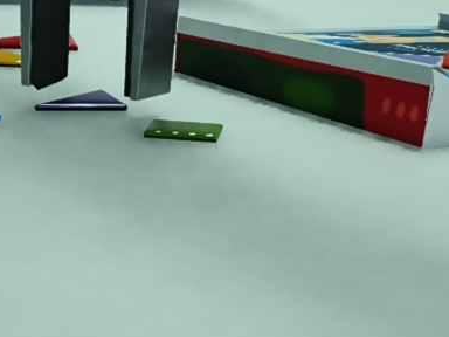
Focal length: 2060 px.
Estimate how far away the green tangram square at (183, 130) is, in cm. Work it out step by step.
Actual span ≈ 3.0 cm
Edges: (147, 128), (220, 133)
Apparent span = √((220 − 147)² + (133 − 128)²) = 73 px
Depth = focal length × actual span / apparent span = 2060 × 3.0 / 73 = 84.7 cm
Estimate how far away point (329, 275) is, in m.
0.63
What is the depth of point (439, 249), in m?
0.67
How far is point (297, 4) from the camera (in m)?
1.30
